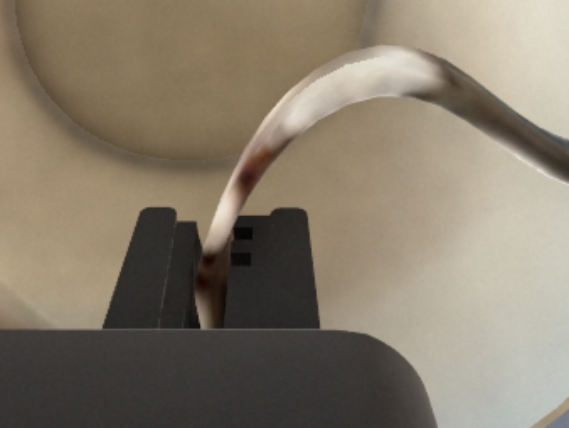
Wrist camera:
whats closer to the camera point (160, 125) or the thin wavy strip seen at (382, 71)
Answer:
thin wavy strip seen at (382, 71)
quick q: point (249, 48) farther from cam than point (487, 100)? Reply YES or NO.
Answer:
YES.
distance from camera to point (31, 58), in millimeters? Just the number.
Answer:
222
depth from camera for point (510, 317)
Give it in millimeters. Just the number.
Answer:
166
